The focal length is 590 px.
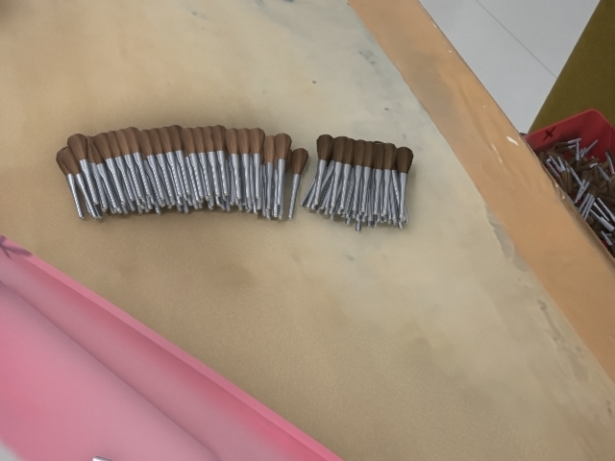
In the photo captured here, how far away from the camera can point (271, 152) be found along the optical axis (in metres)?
0.314

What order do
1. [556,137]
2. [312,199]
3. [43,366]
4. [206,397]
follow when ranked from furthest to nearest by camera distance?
[556,137]
[312,199]
[43,366]
[206,397]

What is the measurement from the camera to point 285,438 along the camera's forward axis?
0.157 metres

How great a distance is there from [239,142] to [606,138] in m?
0.419

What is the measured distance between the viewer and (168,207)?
29.9 cm

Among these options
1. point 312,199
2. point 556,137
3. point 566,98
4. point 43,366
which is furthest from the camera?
point 566,98

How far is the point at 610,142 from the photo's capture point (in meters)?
0.570

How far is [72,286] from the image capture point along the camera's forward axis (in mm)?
175

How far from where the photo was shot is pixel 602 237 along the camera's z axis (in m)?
0.541

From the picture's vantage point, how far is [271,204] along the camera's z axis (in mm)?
297

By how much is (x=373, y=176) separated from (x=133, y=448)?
0.186 meters

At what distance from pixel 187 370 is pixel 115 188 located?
162mm

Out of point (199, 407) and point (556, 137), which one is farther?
point (556, 137)

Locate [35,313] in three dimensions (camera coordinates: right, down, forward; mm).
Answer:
(-94, 29, 202)

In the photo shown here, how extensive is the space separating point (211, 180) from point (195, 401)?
15.1cm

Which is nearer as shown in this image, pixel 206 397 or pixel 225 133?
pixel 206 397

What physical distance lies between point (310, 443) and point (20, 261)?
0.345 ft

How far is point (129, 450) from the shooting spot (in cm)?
17.9

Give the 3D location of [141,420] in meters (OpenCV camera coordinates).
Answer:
(-0.052, 0.060, 0.185)

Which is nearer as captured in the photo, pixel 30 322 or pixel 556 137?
pixel 30 322

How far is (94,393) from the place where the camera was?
0.619ft

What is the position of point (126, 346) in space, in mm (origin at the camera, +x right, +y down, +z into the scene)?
(-55, 35, 178)
